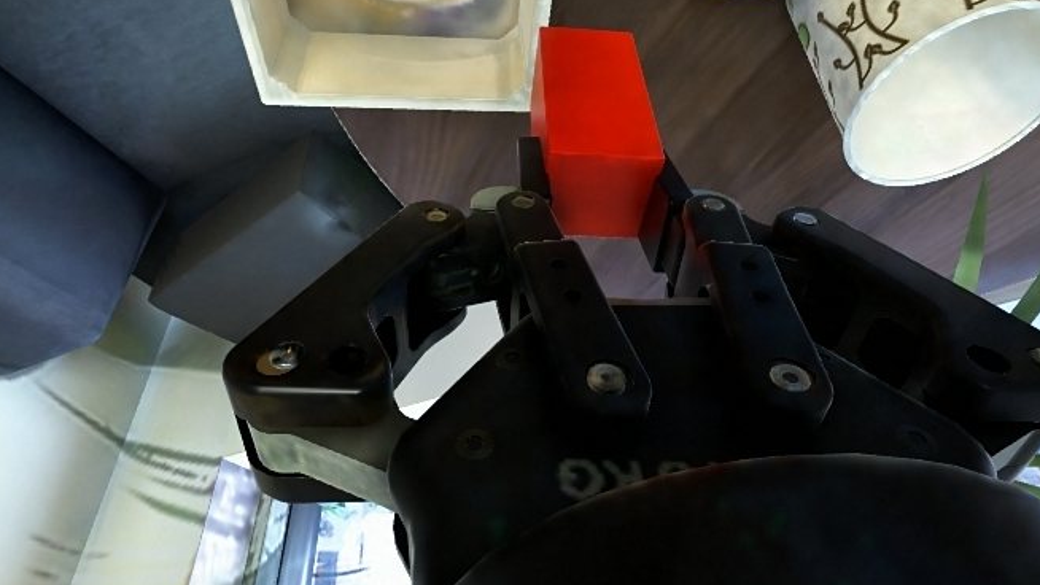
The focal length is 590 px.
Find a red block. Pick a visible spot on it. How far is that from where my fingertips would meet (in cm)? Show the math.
Where the fingertips would meet: pixel (583, 168), depth ≈ 17.3 cm
Red block: pixel (582, 164), depth ≈ 14.3 cm
Ahead = object depth − fingertip depth = 14.3 − 17.3 = -3.0 cm
Right of the fingertips ≈ -0.3 cm
Down from the fingertips ≈ 0.4 cm
Straight-line distance = √(ahead² + right² + down²) = √((-3.0)² + (-0.3)² + 0.4²) = 3.0 cm
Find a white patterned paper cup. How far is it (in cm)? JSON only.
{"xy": [943, 92], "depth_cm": 28.6}
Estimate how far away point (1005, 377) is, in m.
0.09
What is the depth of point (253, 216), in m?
1.08
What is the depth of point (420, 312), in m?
0.13
